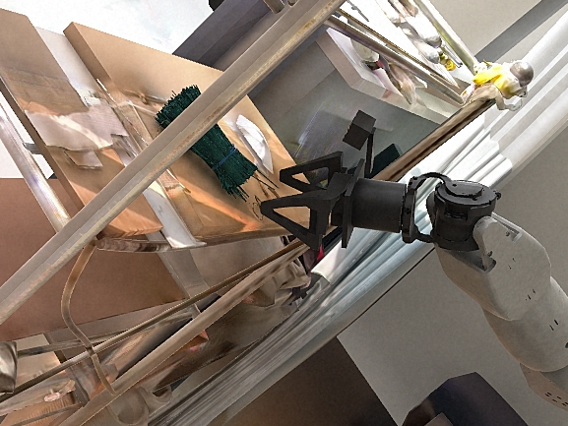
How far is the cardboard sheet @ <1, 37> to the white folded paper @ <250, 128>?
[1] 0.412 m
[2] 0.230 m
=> 1
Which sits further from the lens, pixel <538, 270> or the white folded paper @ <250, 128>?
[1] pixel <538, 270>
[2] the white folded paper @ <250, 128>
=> 2
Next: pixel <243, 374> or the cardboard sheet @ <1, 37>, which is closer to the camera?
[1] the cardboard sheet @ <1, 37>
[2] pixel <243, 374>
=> 1
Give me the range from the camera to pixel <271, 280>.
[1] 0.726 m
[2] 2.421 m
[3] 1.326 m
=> 3
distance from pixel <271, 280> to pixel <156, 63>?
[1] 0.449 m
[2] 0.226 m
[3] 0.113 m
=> 1
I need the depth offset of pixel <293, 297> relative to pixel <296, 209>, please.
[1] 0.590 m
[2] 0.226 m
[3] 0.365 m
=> 3
